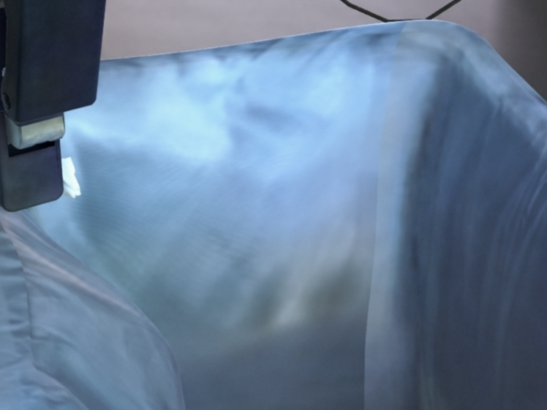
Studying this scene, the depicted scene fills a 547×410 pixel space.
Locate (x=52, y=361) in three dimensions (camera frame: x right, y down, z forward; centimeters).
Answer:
(-7.9, 5.6, 55.0)

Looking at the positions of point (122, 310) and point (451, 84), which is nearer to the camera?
point (122, 310)

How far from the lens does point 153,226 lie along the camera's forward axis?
74.9 centimetres

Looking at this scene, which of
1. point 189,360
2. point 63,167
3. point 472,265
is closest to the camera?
point 63,167

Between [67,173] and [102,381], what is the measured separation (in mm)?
88

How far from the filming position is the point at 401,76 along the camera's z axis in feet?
2.531

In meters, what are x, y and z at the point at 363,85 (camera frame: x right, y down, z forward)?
(0.045, -0.060, 0.767)

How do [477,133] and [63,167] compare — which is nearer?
[63,167]

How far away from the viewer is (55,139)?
1.616 feet

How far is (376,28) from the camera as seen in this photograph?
2.554ft

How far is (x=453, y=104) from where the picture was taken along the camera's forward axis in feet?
2.506

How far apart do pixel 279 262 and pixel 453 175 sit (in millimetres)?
96

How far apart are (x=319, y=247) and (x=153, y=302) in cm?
8.7

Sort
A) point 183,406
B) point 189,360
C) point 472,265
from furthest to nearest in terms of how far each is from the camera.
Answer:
point 189,360
point 472,265
point 183,406

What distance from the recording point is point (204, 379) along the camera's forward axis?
0.768 m

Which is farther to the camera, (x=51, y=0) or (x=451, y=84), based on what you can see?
(x=451, y=84)

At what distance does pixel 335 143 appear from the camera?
764mm

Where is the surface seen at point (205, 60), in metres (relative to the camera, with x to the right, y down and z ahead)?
(-0.034, -0.072, 0.764)

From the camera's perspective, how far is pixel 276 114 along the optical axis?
0.760 metres

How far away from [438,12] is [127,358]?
92.6cm

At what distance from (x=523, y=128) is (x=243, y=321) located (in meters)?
0.169

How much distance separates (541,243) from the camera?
2.161 feet

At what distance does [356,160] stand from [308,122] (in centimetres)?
3.1
